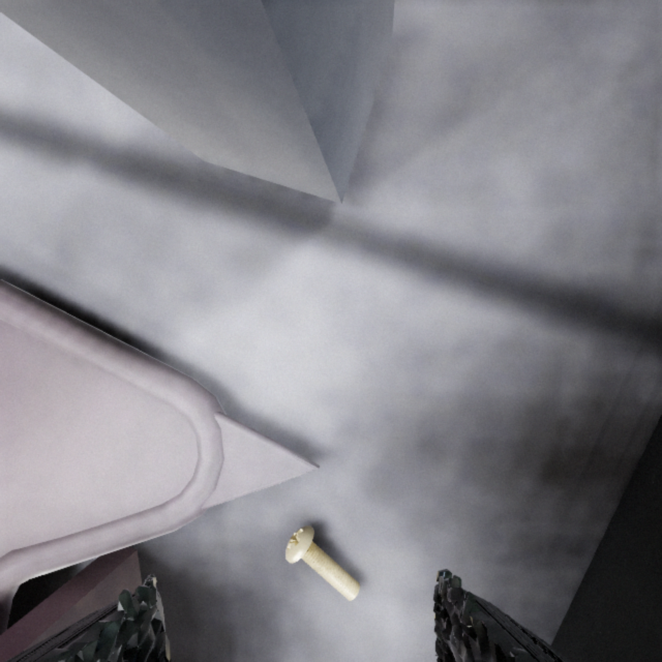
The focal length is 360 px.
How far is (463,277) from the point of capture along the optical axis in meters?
0.11

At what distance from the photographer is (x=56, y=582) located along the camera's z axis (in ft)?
0.45

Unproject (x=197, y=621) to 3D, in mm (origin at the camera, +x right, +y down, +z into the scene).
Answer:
(-50, 108, 133)

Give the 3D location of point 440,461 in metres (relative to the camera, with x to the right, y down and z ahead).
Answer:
(0.035, 0.042, 0.114)

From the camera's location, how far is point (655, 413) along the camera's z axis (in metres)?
0.10

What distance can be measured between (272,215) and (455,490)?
0.344 feet

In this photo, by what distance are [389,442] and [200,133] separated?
9.9cm

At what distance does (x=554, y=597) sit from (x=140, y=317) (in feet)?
0.54

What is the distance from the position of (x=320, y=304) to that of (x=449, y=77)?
7.4cm

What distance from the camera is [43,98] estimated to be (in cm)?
11.4

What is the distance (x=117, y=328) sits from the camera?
0.12 metres

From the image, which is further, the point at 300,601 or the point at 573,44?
the point at 300,601

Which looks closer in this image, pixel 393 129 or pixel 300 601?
pixel 393 129

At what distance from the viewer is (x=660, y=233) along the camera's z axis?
99 millimetres

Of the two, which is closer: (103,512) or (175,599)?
(103,512)

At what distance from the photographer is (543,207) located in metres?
0.10

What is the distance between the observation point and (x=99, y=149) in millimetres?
114
